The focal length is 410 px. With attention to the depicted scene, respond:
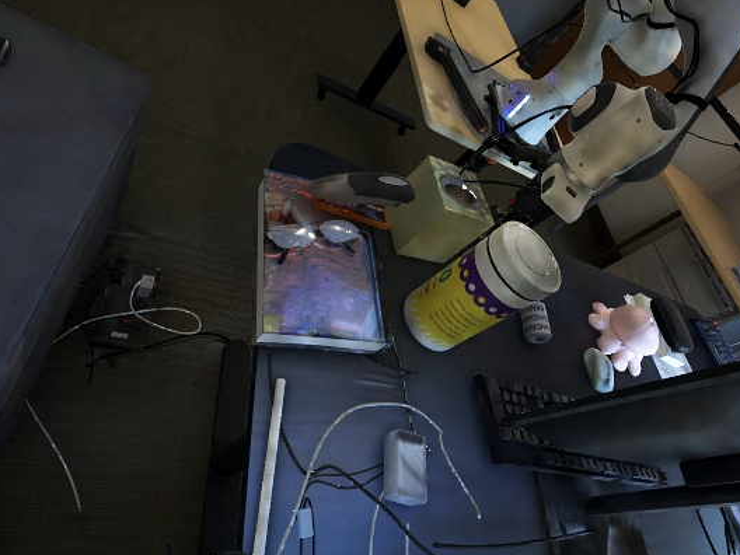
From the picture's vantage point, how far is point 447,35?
4.399 ft

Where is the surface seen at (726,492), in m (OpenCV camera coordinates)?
(0.433, 0.261, 0.497)

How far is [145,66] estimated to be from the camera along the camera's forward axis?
1.574m

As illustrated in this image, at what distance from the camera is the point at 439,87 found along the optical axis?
1.110 metres

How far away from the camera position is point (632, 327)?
90.5 cm

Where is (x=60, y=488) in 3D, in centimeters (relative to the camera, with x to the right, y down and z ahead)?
(-65.0, 44.4, 88.1)

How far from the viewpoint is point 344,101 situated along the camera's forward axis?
2.215 m

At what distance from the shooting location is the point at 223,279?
1321 millimetres

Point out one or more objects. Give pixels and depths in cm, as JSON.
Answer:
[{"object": "hardcover book", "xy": [346, 303], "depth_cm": 52.3}, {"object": "wipes canister", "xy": [499, 278], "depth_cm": 50.4}, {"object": "glasses", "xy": [303, 231], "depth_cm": 52.1}, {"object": "white power adapter", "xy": [412, 474], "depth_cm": 47.8}]

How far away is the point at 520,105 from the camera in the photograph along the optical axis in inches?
44.44

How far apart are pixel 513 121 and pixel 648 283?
61.70 inches

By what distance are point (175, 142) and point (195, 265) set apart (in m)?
0.504

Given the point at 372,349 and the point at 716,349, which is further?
the point at 716,349

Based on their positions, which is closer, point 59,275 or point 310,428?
point 310,428

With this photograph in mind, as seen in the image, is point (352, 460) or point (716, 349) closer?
point (352, 460)

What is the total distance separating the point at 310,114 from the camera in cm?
199.7

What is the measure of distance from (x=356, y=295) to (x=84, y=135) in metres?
0.676

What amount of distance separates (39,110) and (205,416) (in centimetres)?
77.3
